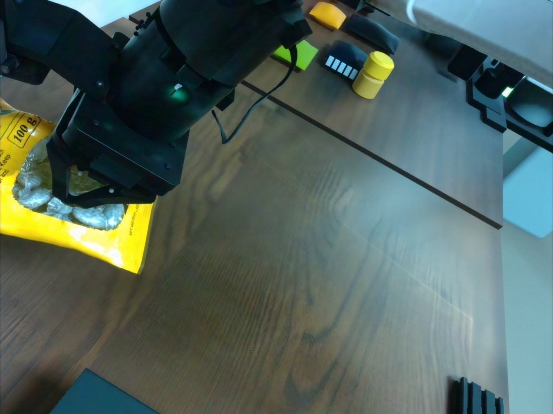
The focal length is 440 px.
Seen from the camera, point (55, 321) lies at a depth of 43.4cm.
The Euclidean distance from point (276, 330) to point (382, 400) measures 14.6cm.
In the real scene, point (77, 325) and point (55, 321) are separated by 2.1cm, point to point.
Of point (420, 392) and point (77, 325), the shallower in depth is point (77, 325).
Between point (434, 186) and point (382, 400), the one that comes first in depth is point (382, 400).
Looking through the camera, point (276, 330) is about 51.9cm away.
